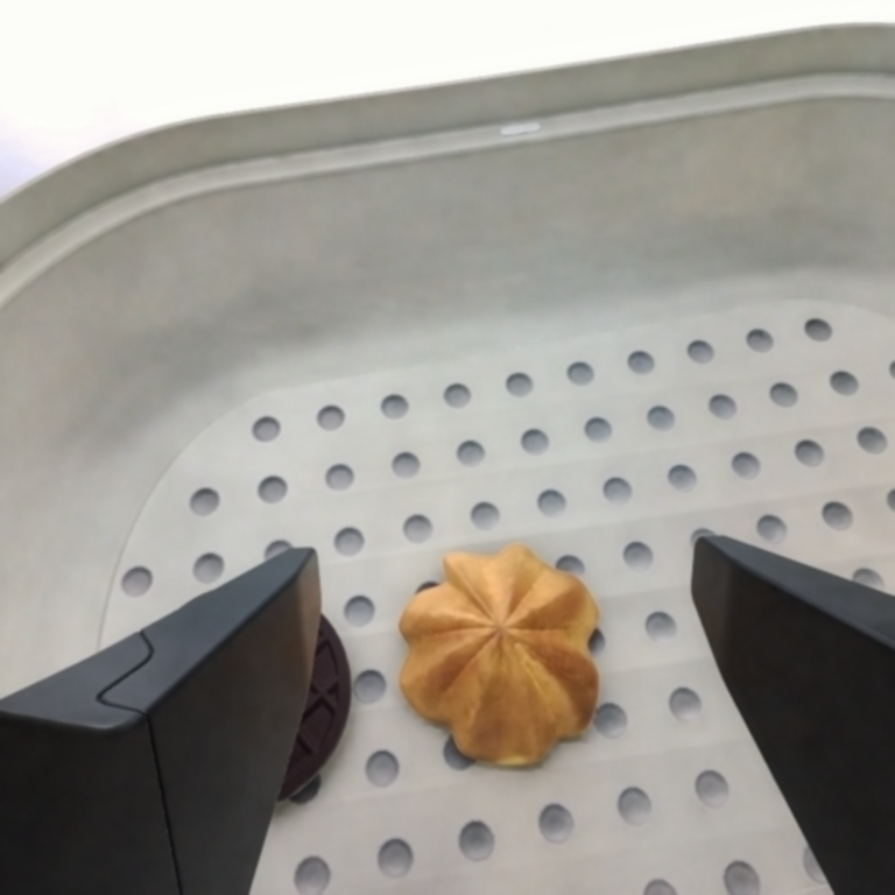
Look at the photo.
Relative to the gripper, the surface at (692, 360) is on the right.
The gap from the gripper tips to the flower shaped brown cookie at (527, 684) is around 0.038m.
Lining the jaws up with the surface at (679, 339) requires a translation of 0.052m to the right and 0.022m up.
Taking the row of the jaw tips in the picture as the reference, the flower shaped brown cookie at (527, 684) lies below it.
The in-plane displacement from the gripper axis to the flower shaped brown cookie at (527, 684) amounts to 0.007m to the right and 0.033m down.
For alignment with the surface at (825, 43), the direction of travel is right.
